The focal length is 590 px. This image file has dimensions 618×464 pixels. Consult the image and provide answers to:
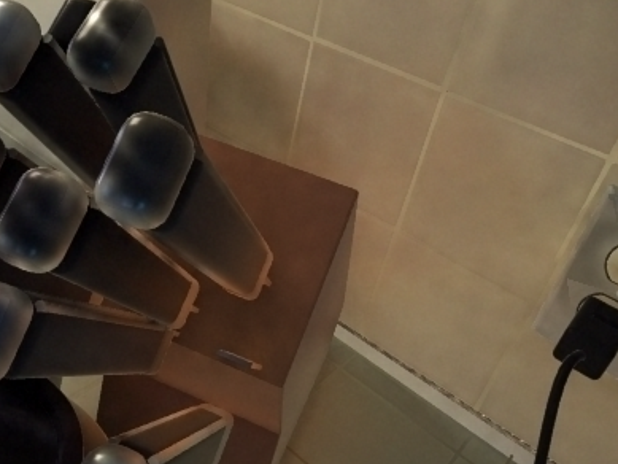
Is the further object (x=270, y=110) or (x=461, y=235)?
(x=270, y=110)

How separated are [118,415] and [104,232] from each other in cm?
23.1

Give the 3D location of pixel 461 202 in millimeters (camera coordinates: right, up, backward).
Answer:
(106, 20, -417)

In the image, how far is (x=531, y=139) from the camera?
1.225ft

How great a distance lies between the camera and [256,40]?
0.478 meters

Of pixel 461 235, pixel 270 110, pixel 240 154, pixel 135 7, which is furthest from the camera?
pixel 270 110

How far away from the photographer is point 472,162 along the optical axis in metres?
0.402

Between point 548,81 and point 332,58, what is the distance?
6.10 inches

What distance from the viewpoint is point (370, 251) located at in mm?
480

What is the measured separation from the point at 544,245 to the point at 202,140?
236mm

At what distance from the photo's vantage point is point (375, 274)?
485 millimetres

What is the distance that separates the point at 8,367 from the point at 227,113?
40.8cm

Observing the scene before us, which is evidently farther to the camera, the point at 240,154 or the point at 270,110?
the point at 270,110

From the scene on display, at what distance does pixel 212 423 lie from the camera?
0.208 meters

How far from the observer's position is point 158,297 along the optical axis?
8.31 inches

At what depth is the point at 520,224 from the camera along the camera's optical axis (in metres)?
0.396

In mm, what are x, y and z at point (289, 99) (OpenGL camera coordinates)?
(-16, 106, -478)

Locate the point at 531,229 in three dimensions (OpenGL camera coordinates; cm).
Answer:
(14.5, 0.1, -39.3)

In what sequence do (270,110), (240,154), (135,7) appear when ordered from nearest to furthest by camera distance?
(135,7)
(240,154)
(270,110)

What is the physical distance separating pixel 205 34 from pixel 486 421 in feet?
1.221

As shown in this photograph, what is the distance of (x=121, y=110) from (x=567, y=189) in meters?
0.297

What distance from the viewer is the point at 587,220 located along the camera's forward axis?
1.212ft
